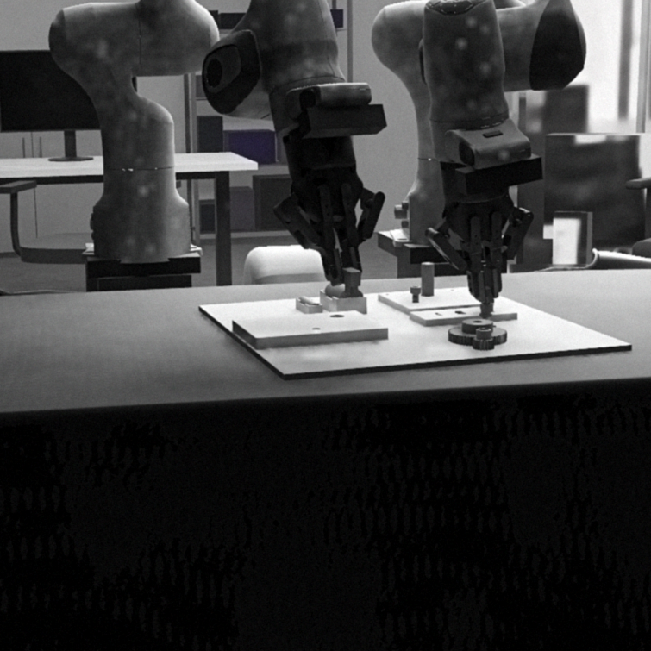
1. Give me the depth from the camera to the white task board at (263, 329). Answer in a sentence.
In camera coordinates, the white task board at (263, 329) has a depth of 1.33 meters.
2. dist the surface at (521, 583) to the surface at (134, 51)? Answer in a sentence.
The 3D distance between the surface at (521, 583) and the surface at (134, 51) comes to 0.98 meters.
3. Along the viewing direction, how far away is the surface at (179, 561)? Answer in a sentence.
From where the picture was taken, the surface at (179, 561) is about 1.12 meters away.
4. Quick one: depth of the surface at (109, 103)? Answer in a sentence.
The distance from the camera to the surface at (109, 103) comes out to 1.78 meters.
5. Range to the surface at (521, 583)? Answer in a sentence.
From the look of it, the surface at (521, 583) is 1.20 meters from the camera.
